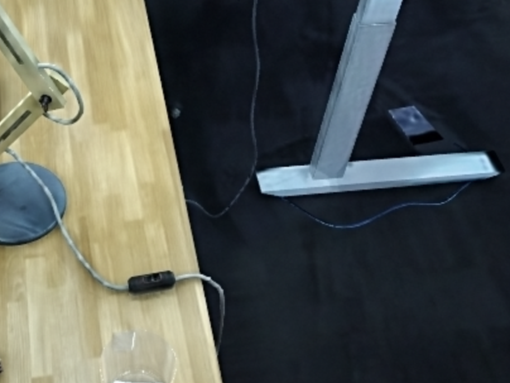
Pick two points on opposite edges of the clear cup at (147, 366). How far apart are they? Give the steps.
Real span ≈ 9.0 cm
Opposite edges: (99, 366), (176, 366)
Apparent span = 176 - 99 = 77 px
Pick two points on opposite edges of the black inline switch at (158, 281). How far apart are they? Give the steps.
Real span ≈ 6.3 cm
Opposite edges: (128, 287), (175, 279)
Apparent span = sqrt((175 - 128)^2 + (287 - 279)^2) = 48 px
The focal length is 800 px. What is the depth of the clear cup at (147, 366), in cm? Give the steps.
Distance from the camera = focal length * real span / apparent span = 800 * 9.0 / 77 = 93.5 cm
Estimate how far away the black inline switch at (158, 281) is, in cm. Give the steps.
Distance from the camera = focal length * real span / apparent span = 800 * 6.3 / 48 = 105.0 cm
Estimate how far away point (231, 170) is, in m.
2.208
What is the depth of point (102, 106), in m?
1.308
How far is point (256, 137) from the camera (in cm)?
229.5
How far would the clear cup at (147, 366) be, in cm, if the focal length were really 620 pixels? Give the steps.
Distance from the camera = focal length * real span / apparent span = 620 * 9.0 / 77 = 72.5 cm
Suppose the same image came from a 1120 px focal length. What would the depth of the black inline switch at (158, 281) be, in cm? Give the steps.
Distance from the camera = focal length * real span / apparent span = 1120 * 6.3 / 48 = 147.0 cm
